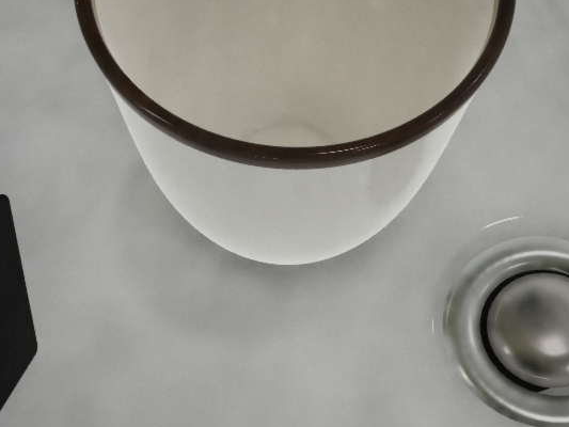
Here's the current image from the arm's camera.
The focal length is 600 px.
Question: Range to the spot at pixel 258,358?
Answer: about 0.175m

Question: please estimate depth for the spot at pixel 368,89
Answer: about 0.179m

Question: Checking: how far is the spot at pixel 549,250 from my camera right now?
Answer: about 0.186m

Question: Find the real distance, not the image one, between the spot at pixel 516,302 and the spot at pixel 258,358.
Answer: about 0.077m

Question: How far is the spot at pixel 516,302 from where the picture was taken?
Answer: about 0.177m

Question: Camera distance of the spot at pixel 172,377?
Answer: about 0.172m

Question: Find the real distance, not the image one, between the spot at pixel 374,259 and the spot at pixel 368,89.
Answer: about 0.052m

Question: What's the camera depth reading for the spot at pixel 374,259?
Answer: about 0.188m

